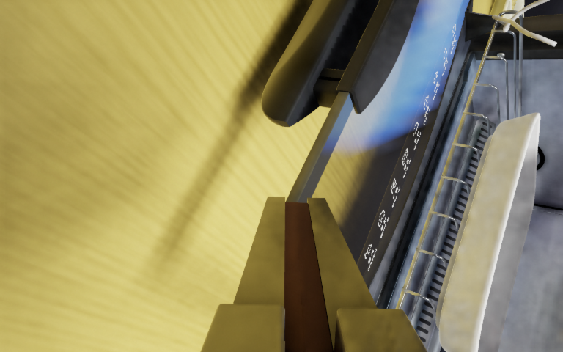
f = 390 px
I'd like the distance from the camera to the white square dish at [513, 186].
Close to 0.191 metres.
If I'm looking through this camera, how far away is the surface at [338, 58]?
Depth: 0.149 metres.
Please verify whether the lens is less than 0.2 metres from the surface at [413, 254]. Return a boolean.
False
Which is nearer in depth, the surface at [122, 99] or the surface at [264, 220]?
Pretty sure it's the surface at [264, 220].
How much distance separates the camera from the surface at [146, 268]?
0.138 metres or so.
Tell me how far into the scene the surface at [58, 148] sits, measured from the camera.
The surface at [58, 148] sits about 0.107 metres away.
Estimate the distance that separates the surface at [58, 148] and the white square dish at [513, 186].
0.196 metres or so.
